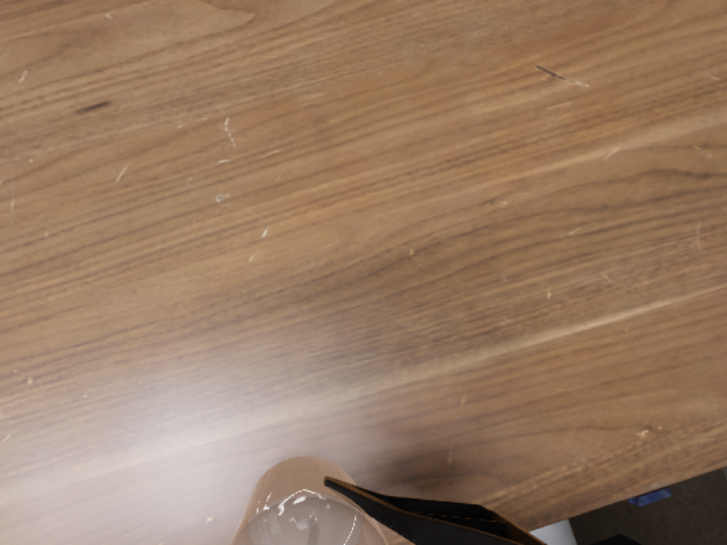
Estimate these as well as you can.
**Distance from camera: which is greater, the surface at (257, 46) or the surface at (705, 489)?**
the surface at (705, 489)

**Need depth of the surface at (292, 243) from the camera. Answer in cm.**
I'd estimate 38.2cm.

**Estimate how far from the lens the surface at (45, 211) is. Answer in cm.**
The surface at (45, 211) sits about 36.9cm away.

